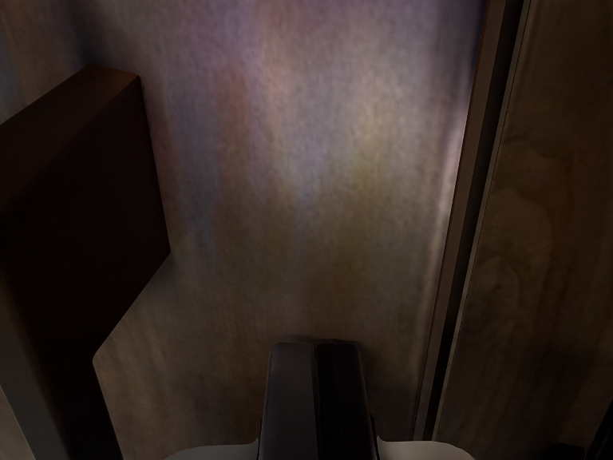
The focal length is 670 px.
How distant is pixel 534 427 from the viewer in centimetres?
25.2

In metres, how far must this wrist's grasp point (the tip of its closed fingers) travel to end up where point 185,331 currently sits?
0.030

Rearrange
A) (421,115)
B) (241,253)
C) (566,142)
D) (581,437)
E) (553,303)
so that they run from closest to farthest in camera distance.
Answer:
(421,115), (241,253), (566,142), (553,303), (581,437)

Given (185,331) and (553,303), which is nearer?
(185,331)

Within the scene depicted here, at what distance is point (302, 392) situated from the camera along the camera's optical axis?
0.302 feet

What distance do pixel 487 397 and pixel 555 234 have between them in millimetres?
80

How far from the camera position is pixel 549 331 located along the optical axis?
220mm

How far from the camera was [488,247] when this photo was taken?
20.4cm

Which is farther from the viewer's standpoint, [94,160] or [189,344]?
[189,344]

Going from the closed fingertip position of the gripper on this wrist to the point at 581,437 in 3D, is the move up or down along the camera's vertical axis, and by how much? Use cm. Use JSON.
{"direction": "down", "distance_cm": 5.0}

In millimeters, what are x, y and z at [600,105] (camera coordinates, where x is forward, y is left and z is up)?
(169, -74, 32)

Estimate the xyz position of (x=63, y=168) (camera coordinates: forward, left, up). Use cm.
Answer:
(8.2, 3.0, 0.8)

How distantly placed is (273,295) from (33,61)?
0.052 m

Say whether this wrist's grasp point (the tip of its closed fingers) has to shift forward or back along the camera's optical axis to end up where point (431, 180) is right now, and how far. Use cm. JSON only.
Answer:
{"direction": "back", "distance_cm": 2.6}

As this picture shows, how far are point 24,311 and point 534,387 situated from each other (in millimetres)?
201

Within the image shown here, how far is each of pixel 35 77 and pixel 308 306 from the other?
5.6 centimetres

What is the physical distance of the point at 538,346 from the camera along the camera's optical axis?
22.6cm

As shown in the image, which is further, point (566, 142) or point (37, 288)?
point (566, 142)

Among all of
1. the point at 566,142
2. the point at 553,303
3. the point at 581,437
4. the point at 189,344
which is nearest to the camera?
the point at 189,344

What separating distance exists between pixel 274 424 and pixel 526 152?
0.410ft

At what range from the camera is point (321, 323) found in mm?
112

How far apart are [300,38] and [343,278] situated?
3.9 cm

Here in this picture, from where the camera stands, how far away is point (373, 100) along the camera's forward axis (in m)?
0.083

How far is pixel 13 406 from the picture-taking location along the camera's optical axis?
9.6cm

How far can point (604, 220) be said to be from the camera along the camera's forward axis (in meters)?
0.189

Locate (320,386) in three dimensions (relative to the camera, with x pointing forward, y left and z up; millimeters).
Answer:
(95, -2, -22)

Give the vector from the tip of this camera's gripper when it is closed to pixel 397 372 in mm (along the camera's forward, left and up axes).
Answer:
(0, -14, 4)
